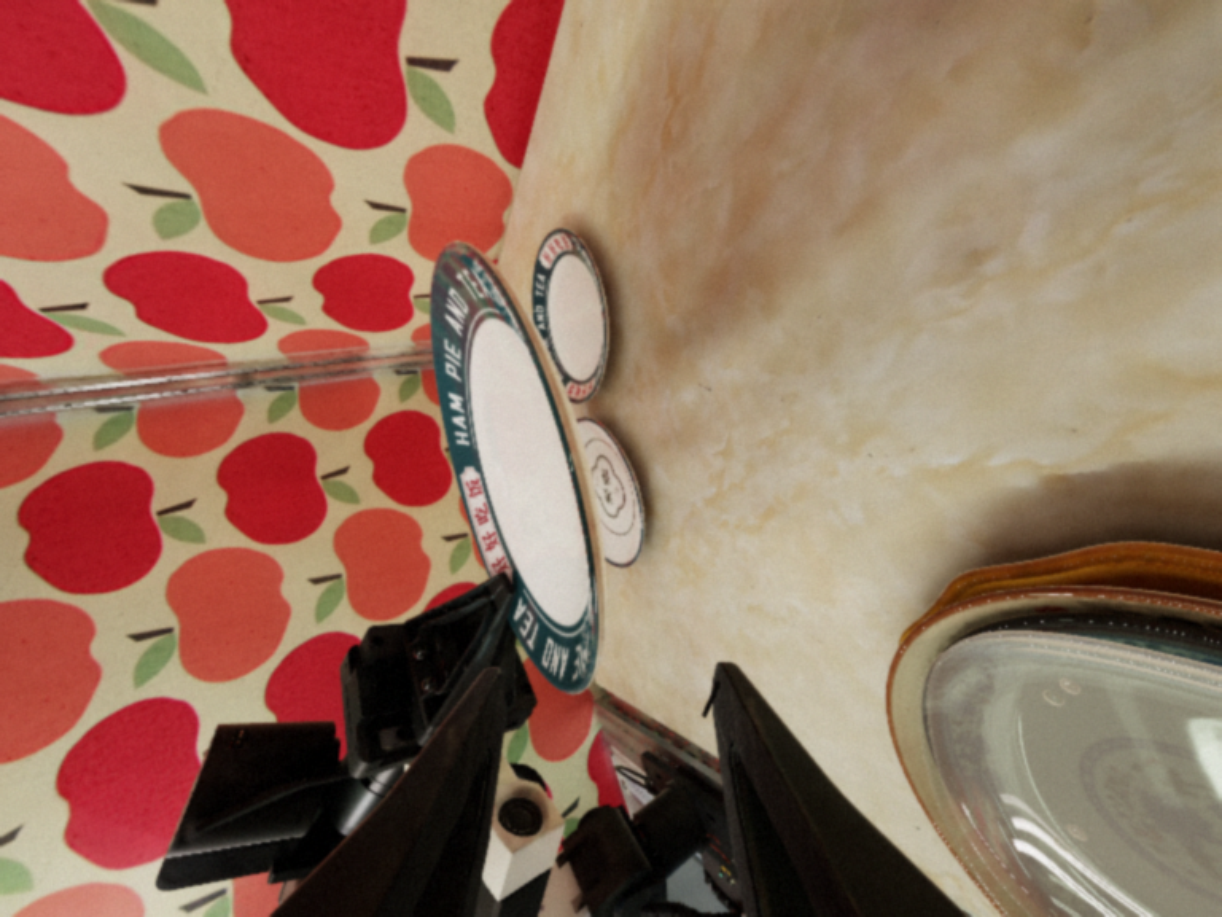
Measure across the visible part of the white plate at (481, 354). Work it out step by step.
Physical size ≈ 15.2 cm
Opposite edges: (459, 240), (582, 690)
Size in pixels = √((582 - 459)² + (690 - 240)²) = 467 px
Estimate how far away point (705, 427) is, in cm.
32.5
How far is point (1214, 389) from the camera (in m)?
0.126
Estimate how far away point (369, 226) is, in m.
0.518
